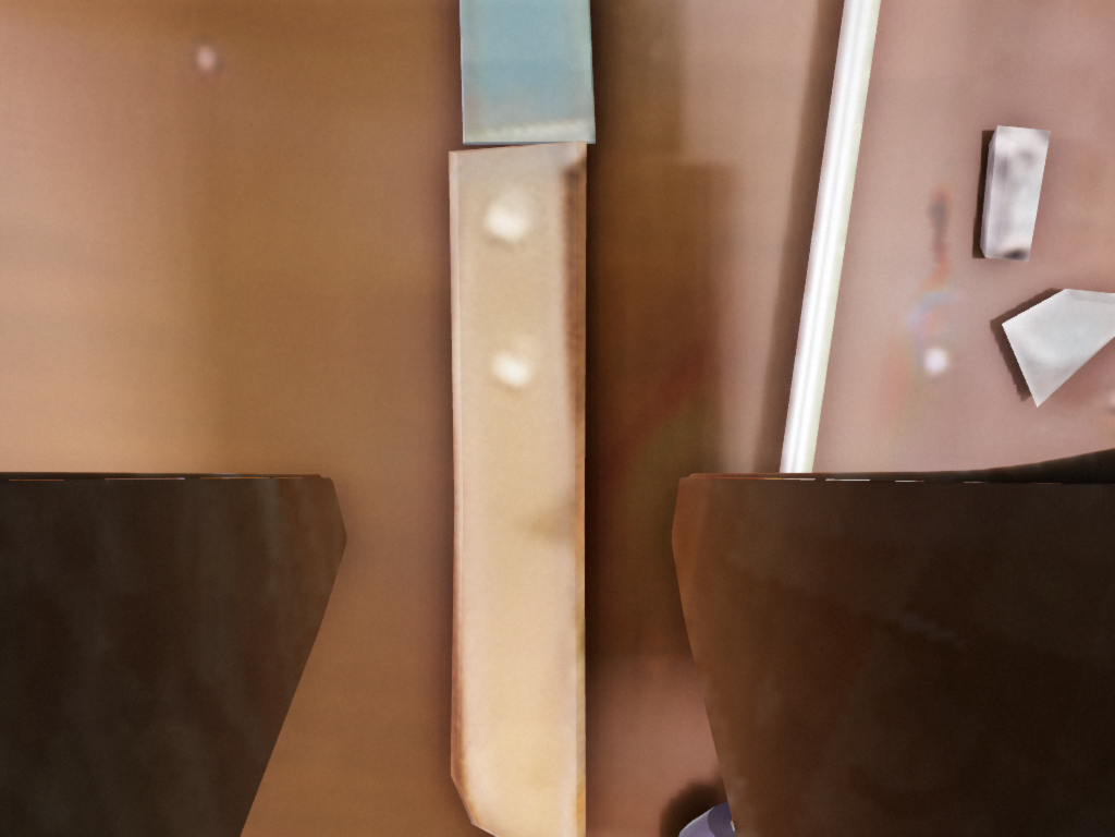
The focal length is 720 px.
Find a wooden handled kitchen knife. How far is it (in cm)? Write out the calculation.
Pixel: (499, 532)
Edges: (452, 418), (584, 418)
Span in pixels = 584 − 452 = 132 px
Real span ≈ 2.0 cm
Distance = focal length × real span / span in pixels = 720 × 2.0 / 132 = 10.9 cm
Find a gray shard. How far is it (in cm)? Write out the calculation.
Pixel: (1069, 320)
Edges: (1047, 298), (1083, 364)
Span in pixels = √((1083 − 1047)² + (364 − 298)²) = 75 px
Real span ≈ 1.1 cm
Distance = focal length × real span / span in pixels = 720 × 1.1 / 75 = 10.6 cm
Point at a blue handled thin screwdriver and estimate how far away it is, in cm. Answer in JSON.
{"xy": [816, 287], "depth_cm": 10.2}
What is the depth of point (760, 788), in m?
0.060
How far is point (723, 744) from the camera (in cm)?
7.2
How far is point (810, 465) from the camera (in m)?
0.106
